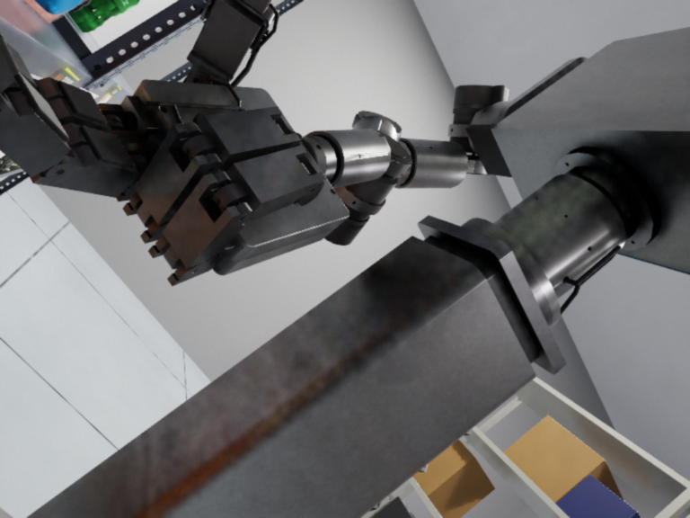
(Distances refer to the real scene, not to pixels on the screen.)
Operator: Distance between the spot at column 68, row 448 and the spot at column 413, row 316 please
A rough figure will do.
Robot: approximately 172 centimetres
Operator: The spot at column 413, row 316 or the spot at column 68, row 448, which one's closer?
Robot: the spot at column 413, row 316
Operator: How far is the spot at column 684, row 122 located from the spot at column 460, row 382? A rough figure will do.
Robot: approximately 29 centimetres
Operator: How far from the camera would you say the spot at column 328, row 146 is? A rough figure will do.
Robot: approximately 41 centimetres
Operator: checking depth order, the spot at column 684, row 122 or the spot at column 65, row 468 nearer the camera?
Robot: the spot at column 684, row 122
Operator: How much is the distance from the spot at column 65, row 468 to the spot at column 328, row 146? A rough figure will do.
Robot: approximately 168 centimetres
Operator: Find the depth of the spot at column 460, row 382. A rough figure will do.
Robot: approximately 45 centimetres
